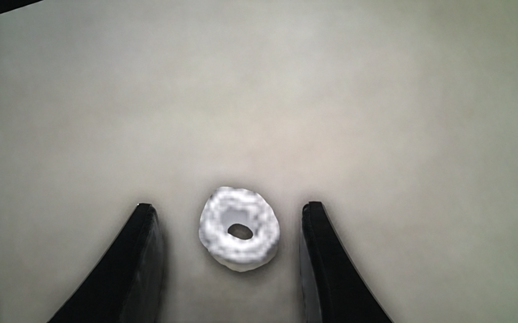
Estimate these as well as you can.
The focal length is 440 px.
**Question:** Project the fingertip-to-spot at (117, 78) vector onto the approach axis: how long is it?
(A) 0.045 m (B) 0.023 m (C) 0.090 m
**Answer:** (A)

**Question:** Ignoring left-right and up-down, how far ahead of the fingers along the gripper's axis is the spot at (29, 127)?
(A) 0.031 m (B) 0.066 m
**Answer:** (A)

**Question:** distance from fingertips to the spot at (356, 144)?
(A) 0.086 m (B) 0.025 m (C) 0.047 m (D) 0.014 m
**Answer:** (C)

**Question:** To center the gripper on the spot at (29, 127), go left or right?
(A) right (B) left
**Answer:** (B)

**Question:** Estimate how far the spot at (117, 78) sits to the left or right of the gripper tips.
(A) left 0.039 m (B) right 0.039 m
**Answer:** (A)

